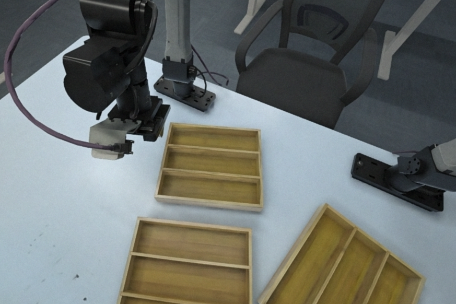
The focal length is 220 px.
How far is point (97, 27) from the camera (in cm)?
29.5
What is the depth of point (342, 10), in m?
1.03
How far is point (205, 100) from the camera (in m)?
0.68
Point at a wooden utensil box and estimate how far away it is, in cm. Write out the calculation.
Pixel: (216, 161)
Endpoints: (162, 161), (262, 170)
Size in pixels = √((262 - 162)² + (170 - 161)²) = 100 px
Physical size ≈ 25.2 cm
Depth = focal length · physical size / size in pixels = 220 · 25.2 / 100 = 55.4 cm
